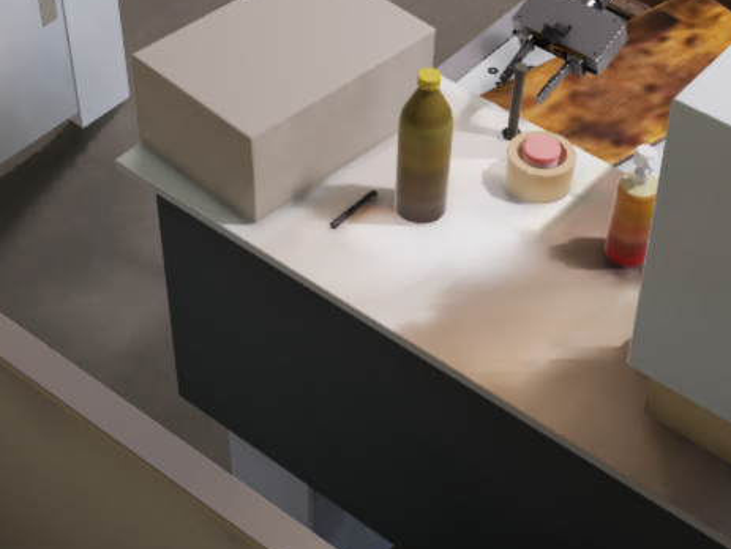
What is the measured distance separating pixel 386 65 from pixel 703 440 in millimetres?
748

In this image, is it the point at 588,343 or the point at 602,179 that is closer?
the point at 588,343

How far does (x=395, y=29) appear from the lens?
2.379m

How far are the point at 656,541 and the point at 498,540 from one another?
33.6 centimetres

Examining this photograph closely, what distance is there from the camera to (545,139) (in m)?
2.351

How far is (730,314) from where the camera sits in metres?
1.833

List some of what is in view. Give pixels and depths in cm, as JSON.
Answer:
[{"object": "grey box", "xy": [264, 114], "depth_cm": 222.4}, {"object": "olive bottle", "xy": [417, 115], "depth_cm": 218.0}]

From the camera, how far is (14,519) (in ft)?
8.040

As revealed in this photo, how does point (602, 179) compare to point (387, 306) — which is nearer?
point (387, 306)

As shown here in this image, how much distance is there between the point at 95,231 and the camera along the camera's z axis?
12.566 feet

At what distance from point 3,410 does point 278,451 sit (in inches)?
23.79

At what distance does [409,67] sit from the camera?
7.831 feet

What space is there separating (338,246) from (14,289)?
5.321 ft

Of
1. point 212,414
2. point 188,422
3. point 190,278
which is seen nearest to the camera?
point 190,278

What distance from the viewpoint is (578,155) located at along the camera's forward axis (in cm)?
244.0

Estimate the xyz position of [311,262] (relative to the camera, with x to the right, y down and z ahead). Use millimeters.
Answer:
(-78, -17, 2255)

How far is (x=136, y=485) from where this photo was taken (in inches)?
80.25

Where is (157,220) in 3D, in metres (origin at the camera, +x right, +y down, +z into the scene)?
(-0.519, -0.136, 3.860)
